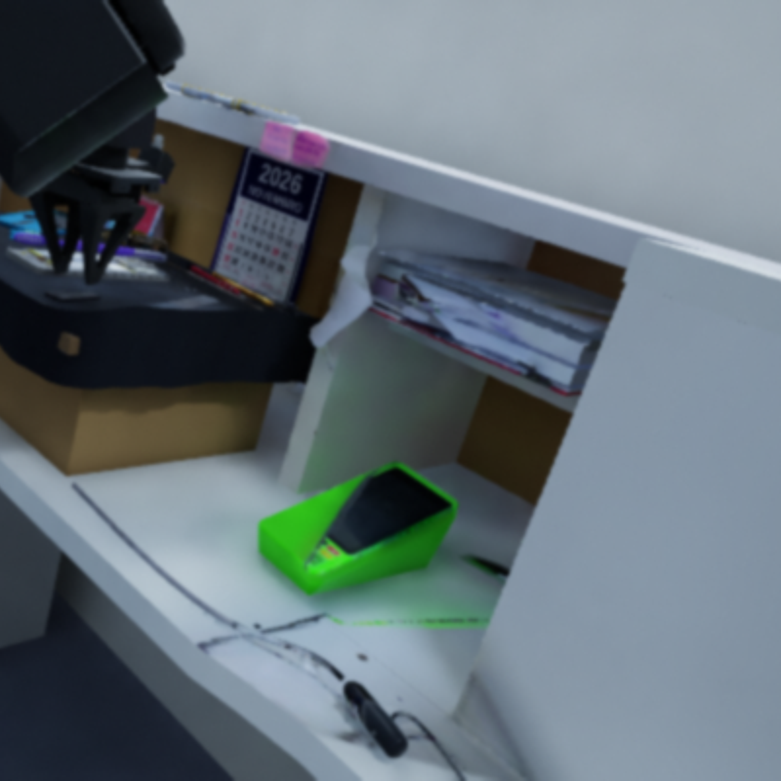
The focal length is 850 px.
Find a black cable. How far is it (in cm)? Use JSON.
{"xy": [375, 715], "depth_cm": 53.2}
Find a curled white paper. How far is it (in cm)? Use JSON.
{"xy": [348, 299], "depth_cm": 78.7}
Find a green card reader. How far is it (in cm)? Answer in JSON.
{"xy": [334, 545], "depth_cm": 69.2}
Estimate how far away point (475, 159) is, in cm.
109.8
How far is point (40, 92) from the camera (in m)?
0.36
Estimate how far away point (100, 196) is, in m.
0.67
